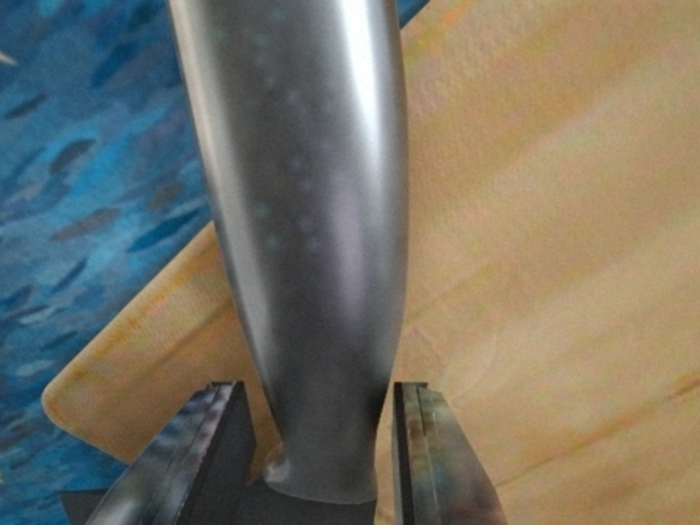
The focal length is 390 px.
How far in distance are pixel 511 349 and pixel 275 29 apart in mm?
105

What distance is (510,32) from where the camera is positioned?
0.249 feet

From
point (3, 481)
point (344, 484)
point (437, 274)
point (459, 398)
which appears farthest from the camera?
point (3, 481)

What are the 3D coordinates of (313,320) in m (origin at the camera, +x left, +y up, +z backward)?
(0.005, -0.009, -0.059)

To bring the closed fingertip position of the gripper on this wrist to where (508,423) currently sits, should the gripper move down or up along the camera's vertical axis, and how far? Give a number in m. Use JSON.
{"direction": "down", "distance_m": 0.024}

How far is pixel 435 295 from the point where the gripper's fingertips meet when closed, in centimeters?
4.2

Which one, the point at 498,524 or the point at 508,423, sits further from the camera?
the point at 508,423

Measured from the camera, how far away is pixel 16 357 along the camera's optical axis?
0.15 meters

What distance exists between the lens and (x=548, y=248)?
0.10 meters

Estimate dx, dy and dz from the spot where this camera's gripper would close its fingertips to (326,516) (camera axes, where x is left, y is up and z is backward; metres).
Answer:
(0.000, -0.034, -0.014)

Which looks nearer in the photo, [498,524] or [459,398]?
[498,524]

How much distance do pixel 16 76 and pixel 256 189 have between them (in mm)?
96

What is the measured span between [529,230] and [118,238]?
11.9cm

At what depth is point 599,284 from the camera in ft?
0.33

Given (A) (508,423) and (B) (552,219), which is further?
(A) (508,423)

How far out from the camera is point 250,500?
0.316 ft

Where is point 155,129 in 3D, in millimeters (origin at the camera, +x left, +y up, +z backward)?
(51, 35, -106)

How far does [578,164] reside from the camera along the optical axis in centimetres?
8.7

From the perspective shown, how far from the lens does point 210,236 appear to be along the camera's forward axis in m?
0.10

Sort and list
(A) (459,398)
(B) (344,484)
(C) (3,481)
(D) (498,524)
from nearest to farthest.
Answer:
(D) (498,524) < (B) (344,484) < (A) (459,398) < (C) (3,481)

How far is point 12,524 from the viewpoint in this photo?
20.1 centimetres

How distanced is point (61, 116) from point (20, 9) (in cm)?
2.3

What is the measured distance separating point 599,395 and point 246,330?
11.8cm

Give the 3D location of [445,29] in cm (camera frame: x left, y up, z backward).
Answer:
(-1.9, 4.7, -7.7)

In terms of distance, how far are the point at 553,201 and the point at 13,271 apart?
0.16 m

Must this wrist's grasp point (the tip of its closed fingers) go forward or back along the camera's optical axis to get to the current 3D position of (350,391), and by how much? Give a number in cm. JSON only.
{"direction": "back", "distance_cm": 1.8}

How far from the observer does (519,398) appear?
123mm
